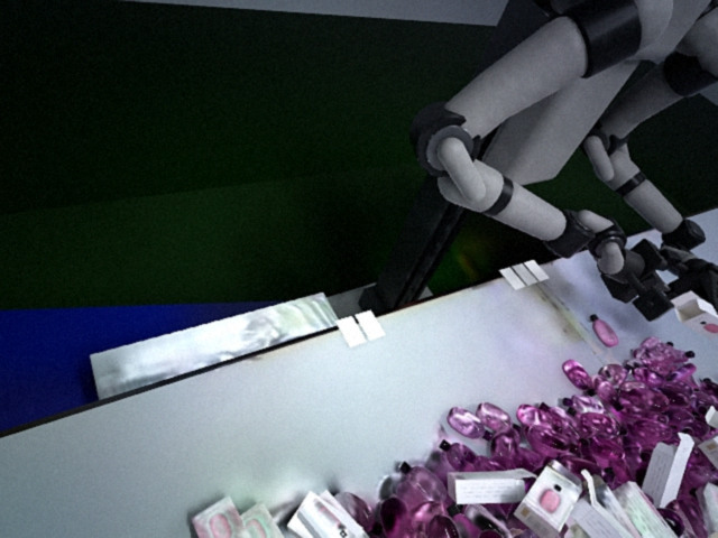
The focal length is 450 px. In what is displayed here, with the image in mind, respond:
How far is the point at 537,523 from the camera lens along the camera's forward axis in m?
0.529

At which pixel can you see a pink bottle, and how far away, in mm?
(608, 396), 805 mm

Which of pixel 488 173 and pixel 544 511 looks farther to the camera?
pixel 488 173

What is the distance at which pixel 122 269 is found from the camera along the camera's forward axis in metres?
1.597

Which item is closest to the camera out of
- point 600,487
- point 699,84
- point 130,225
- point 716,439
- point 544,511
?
point 544,511

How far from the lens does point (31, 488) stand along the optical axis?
52.6cm

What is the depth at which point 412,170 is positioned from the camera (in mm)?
2462

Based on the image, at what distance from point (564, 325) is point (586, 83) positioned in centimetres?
46.6

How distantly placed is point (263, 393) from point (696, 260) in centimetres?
87.4

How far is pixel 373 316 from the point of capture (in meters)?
0.813

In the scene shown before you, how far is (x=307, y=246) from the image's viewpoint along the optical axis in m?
1.903

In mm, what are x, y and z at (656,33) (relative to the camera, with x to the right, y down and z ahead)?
(352, -279, 532)

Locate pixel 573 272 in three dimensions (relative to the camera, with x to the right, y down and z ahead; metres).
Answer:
(0.501, 0.009, 1.051)

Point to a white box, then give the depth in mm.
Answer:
[690,317], 853 mm

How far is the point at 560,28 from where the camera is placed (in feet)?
1.764

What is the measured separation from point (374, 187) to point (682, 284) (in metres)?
1.567

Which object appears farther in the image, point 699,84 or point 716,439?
point 699,84

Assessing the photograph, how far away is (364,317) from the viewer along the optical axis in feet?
2.646

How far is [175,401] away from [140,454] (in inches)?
3.06
